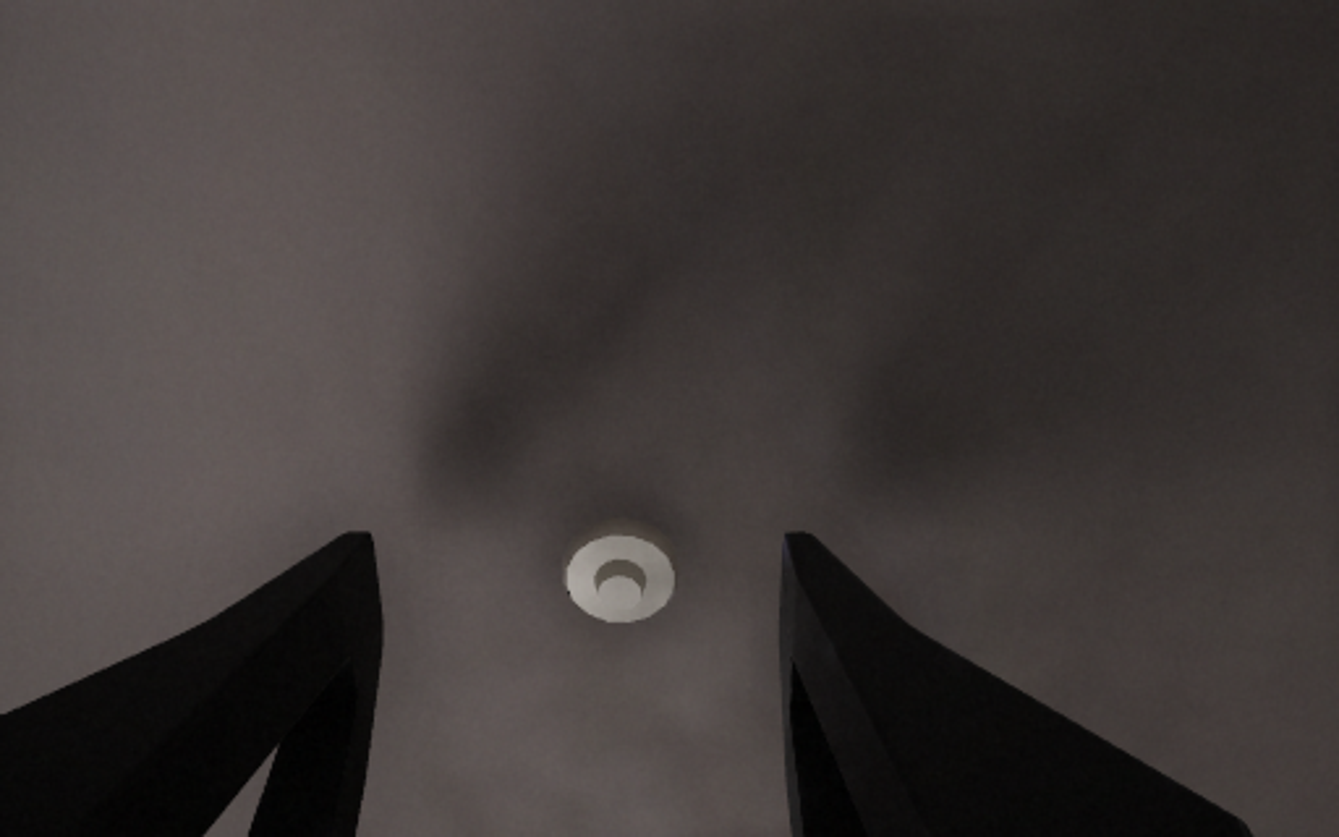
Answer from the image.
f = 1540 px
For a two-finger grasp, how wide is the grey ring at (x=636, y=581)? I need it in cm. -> Approximately 1.3cm.
